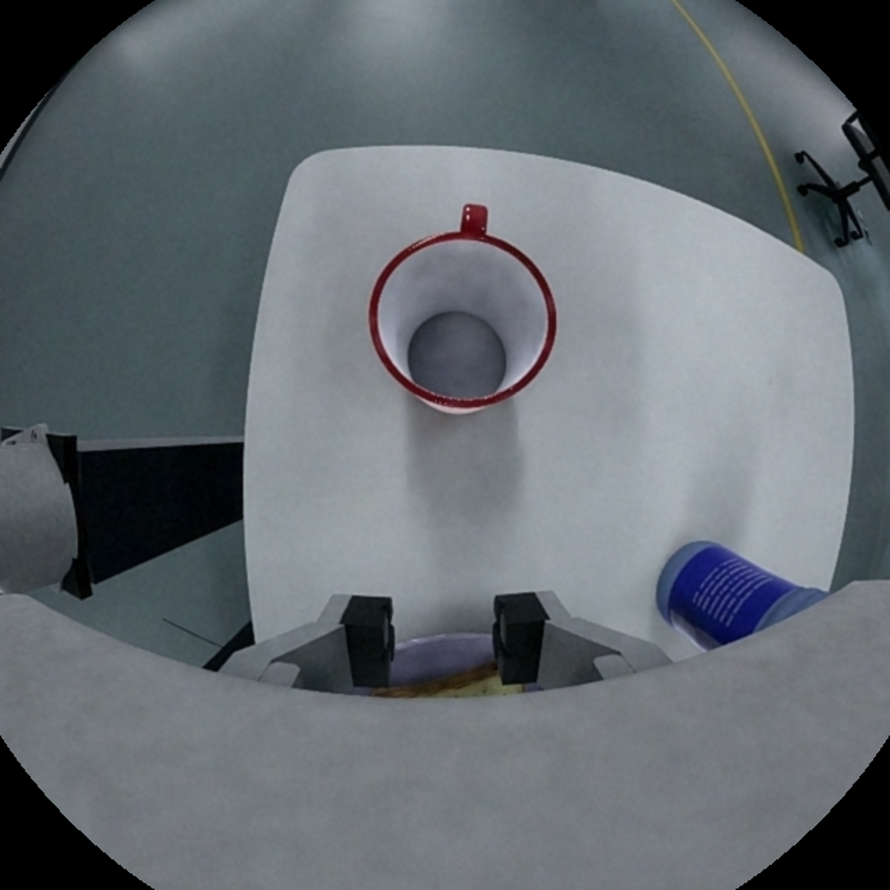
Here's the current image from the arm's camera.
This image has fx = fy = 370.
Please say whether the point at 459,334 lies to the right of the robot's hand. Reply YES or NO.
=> YES
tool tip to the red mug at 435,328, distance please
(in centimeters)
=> It's 17.7 cm.
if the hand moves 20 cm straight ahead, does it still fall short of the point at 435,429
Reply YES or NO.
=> NO
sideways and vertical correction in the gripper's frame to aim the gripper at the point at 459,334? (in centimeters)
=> Move the gripper 1.3 cm right and 10.5 cm up.
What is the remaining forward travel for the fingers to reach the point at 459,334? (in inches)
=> 5.5 in more.
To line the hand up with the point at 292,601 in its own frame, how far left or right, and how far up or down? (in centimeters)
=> In the end effector's frame, pointing the fingers straight at the point at 292,601 calls for a shift of 10.7 cm left and 7.8 cm down.
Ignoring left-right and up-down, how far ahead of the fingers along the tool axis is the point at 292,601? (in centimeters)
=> It's 14.5 cm.
